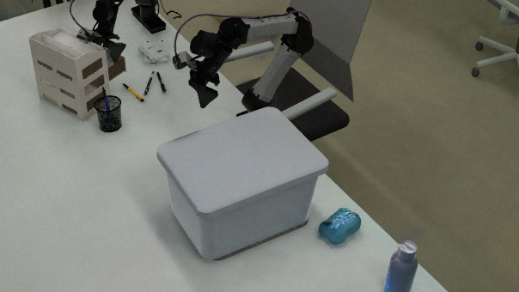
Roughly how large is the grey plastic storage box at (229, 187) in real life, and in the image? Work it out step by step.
Physical size ~ 47.3 cm
Edge pixels: (171, 209), (323, 153)
Apparent size = sqrt((323 - 171)**2 + (209 - 153)**2) = 162 px
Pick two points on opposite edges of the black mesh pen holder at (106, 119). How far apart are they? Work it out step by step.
Physical size ~ 8.4 cm
Edge pixels: (96, 114), (121, 113)
Apparent size = sqrt((121 - 96)**2 + (114 - 113)**2) = 25 px
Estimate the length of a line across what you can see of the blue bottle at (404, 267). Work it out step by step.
Physical size ~ 7.0 cm
Edge pixels: (389, 264), (416, 270)
Apparent size = sqrt((416 - 389)**2 + (270 - 264)**2) = 28 px
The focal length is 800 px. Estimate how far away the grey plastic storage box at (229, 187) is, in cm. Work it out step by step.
Distance from the camera = focal length * physical size / apparent size = 800 * 47.3 / 162 = 233.6 cm
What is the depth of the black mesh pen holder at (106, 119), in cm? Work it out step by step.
Distance from the camera = focal length * physical size / apparent size = 800 * 8.4 / 25 = 268.8 cm
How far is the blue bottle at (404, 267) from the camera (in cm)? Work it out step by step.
Distance from the camera = focal length * physical size / apparent size = 800 * 7.0 / 28 = 200.0 cm
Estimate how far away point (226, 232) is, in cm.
220.2
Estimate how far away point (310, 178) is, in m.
2.207
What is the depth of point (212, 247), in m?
2.221
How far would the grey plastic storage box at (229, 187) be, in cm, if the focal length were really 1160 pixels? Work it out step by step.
Distance from the camera = focal length * physical size / apparent size = 1160 * 47.3 / 162 = 338.7 cm
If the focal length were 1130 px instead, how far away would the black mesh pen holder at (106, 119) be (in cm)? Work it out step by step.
Distance from the camera = focal length * physical size / apparent size = 1130 * 8.4 / 25 = 379.7 cm
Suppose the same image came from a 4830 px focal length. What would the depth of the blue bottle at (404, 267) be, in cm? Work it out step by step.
Distance from the camera = focal length * physical size / apparent size = 4830 * 7.0 / 28 = 1207.5 cm
